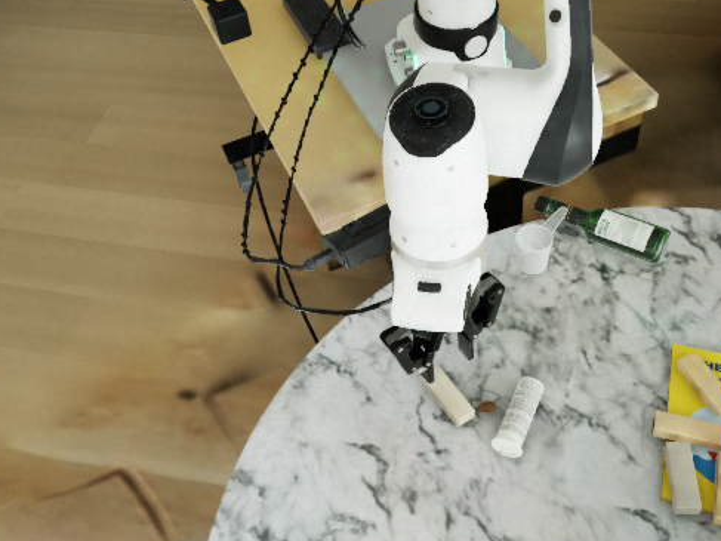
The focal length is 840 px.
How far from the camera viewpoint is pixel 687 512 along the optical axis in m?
0.86

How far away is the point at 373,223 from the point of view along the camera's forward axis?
0.82 meters

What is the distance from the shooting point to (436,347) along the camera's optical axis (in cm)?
85.5

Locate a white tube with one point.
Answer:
(527, 399)

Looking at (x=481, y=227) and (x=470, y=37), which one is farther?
(x=470, y=37)

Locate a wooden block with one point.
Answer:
[440, 393]

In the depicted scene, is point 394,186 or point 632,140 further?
point 632,140

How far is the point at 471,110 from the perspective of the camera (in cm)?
65.6

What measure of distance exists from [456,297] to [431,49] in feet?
1.97

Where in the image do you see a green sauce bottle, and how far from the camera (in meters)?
(638, 242), 1.055 meters

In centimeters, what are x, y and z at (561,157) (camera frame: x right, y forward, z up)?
(17.0, 70.6, 9.5)

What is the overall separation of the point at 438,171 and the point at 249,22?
37.10 inches

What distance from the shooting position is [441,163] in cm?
64.9

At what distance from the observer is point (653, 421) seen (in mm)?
925

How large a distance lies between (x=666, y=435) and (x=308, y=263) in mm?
435

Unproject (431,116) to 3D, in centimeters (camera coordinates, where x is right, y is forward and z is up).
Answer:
(5.6, 65.6, 12.0)

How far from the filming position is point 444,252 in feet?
2.37

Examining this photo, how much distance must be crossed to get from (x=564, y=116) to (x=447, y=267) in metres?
0.16

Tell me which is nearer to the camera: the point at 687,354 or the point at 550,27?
the point at 550,27

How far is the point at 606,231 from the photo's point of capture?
1.07 m
